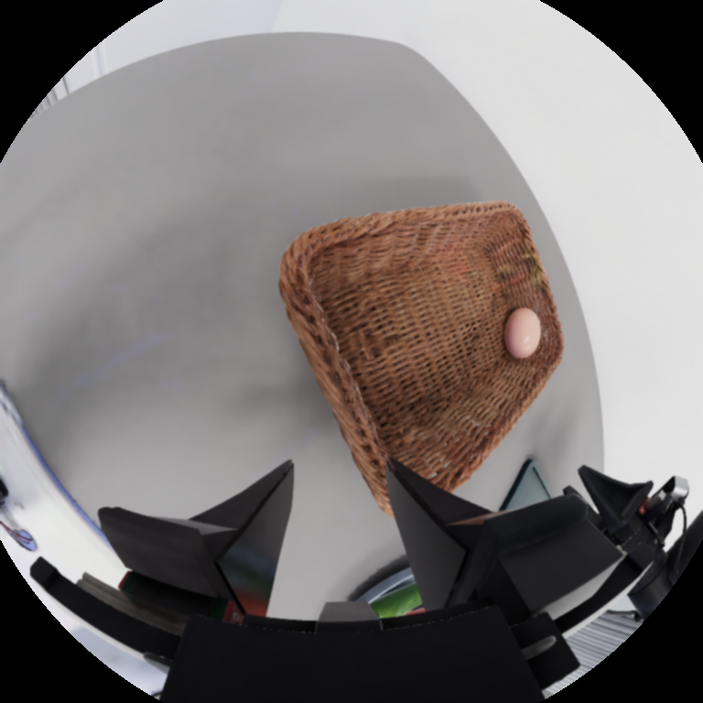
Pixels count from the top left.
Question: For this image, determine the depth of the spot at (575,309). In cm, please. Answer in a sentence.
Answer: In camera coordinates, the spot at (575,309) has a depth of 43.8cm.

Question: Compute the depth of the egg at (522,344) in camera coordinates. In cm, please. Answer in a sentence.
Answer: Measured from the camera, the egg at (522,344) is 25.1cm away.

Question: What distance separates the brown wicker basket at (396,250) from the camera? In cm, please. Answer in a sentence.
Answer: The camera sees the brown wicker basket at (396,250) at a depth of 19.3cm.

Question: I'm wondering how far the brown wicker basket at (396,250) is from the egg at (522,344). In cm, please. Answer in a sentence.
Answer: A string stretched from the egg at (522,344) to the brown wicker basket at (396,250) would measure 17.1cm.

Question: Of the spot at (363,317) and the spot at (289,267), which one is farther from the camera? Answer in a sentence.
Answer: Between the spot at (289,267) and the spot at (363,317), the one lying at greater depth is the spot at (363,317).

